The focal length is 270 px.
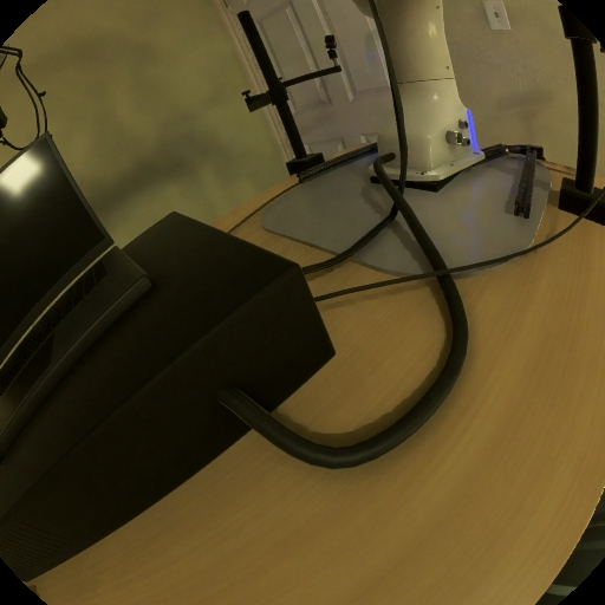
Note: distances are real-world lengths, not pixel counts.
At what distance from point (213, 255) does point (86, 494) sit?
200 mm

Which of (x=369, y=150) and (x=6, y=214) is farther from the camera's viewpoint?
(x=369, y=150)

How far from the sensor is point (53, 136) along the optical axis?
55.1 cm

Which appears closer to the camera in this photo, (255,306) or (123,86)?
(255,306)

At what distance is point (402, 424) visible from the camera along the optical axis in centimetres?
13.1

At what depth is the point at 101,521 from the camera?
0.388 ft

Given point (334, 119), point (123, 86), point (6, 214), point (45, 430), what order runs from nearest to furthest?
point (45, 430) < point (6, 214) < point (123, 86) < point (334, 119)

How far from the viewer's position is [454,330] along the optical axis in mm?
171

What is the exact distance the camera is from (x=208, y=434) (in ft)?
0.505

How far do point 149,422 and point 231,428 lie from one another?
0.057 metres

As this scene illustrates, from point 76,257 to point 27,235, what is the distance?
9.1cm

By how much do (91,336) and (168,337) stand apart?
88 millimetres

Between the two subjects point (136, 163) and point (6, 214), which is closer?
point (6, 214)

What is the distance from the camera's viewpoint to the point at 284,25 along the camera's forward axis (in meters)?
0.805

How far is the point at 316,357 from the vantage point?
0.189 metres

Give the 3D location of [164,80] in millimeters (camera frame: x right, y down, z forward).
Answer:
(-607, -976, 811)

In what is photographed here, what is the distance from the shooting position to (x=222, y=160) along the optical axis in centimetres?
117.9

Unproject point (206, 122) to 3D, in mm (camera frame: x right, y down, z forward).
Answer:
(-458, -857, 1045)

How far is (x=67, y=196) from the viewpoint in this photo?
0.891 ft

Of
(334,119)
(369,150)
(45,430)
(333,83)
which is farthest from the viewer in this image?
(334,119)

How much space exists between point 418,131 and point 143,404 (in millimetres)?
433

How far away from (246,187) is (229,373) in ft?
4.520

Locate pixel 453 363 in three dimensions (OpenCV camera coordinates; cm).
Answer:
(9.5, 3.9, 15.2)
